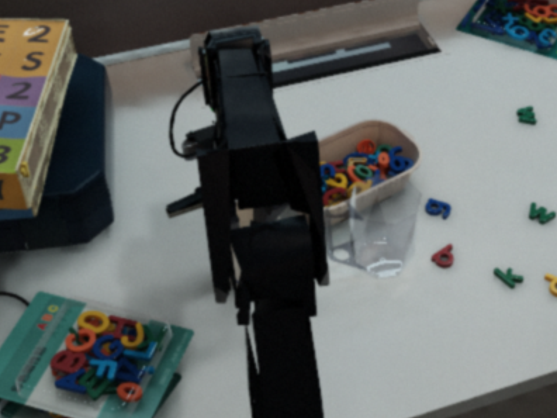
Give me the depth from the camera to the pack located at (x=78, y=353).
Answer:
~979 mm.
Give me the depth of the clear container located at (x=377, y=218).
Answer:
~1113 mm.
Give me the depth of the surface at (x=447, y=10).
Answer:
~1467 mm.
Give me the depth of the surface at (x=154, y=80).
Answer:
~1363 mm.
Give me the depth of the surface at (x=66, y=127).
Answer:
~1159 mm.
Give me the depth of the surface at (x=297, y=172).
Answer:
~661 mm.
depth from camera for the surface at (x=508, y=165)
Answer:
~1216 mm.
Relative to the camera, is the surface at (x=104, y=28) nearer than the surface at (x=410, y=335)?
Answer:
No.
